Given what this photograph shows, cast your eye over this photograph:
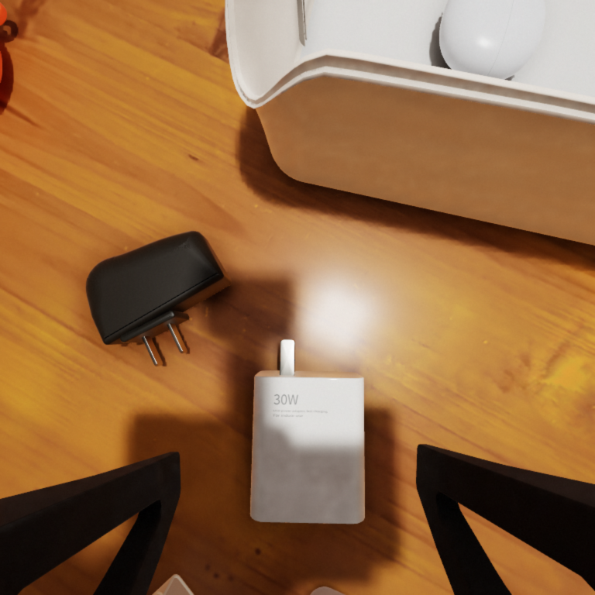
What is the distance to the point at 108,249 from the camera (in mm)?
172

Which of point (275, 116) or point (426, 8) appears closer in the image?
point (275, 116)

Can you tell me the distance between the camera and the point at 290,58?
0.17 metres

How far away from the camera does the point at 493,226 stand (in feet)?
0.56

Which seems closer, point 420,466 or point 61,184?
point 420,466

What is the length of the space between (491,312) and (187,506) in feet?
0.57

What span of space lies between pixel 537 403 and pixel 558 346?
0.099 ft

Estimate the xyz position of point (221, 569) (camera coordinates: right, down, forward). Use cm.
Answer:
(-3.5, 12.5, 15.3)

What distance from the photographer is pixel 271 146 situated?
5.91 inches

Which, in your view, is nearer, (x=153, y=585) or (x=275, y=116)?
(x=275, y=116)

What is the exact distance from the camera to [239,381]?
16.3 centimetres

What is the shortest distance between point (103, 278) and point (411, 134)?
0.449 feet

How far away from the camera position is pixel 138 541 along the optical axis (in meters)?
0.08

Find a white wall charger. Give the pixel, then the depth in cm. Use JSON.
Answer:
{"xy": [313, 408], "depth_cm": 13.5}

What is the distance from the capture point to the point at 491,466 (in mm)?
70

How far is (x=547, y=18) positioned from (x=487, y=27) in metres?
0.06

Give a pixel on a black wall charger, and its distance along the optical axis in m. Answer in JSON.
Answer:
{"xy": [180, 267], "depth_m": 0.148}

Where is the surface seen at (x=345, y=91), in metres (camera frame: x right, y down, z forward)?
(0.014, -0.060, 0.097)

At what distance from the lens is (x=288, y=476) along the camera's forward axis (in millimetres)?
131
